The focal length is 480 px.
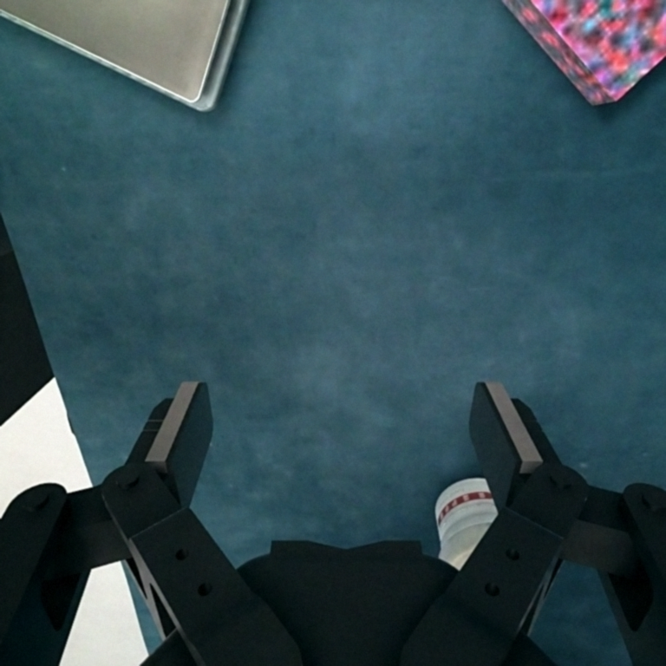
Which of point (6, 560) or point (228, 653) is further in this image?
point (6, 560)

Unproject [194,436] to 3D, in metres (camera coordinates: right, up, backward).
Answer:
(-0.040, -0.030, -0.140)

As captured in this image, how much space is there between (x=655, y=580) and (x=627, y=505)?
0.053 feet

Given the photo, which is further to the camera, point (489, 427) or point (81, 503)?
point (489, 427)

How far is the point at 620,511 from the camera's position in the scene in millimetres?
109

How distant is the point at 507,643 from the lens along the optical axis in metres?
0.075

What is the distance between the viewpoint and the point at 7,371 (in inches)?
16.98

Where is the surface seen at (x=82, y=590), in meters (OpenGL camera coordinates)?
(-0.059, -0.060, -0.114)

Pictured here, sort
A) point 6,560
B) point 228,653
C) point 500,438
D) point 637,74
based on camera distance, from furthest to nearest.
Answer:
point 637,74 > point 500,438 > point 6,560 > point 228,653

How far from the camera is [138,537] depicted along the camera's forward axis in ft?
0.308

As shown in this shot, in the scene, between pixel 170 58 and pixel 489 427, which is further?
pixel 170 58

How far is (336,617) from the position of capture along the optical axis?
0.086 meters

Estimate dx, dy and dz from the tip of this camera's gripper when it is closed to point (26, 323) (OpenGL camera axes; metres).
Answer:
(-0.290, 0.030, -0.291)

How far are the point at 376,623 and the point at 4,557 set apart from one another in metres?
0.073

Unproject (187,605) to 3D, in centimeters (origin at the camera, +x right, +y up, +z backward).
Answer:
(-2.4, -4.6, -8.2)

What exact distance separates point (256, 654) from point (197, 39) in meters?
0.197

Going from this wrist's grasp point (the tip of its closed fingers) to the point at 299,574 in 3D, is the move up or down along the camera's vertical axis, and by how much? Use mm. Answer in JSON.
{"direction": "down", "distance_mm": 26}

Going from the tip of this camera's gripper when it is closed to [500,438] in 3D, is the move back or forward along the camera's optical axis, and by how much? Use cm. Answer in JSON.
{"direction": "back", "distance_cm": 3.2}

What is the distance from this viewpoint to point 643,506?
106mm

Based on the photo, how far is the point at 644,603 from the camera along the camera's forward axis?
4.21 inches

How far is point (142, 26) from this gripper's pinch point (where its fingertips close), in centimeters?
15.5

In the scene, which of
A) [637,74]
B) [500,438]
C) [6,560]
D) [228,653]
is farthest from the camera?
[637,74]

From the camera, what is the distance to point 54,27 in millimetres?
183

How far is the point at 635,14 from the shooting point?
0.175m

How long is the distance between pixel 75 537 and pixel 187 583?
3.9 cm

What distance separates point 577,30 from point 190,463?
201 mm

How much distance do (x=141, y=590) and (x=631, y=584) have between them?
0.112m
